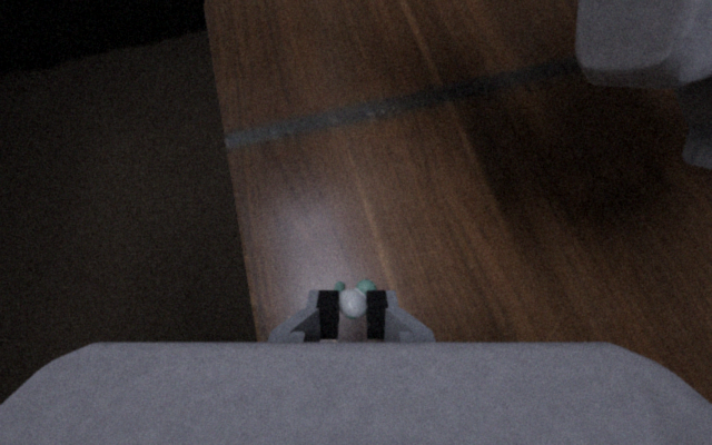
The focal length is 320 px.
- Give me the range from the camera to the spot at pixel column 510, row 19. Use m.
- Around 0.346 metres.
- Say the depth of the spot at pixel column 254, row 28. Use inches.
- 13.6 inches, roughly.
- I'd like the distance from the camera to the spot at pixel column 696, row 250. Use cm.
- I'd say 25.8 centimetres.
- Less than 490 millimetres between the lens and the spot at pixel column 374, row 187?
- Yes.
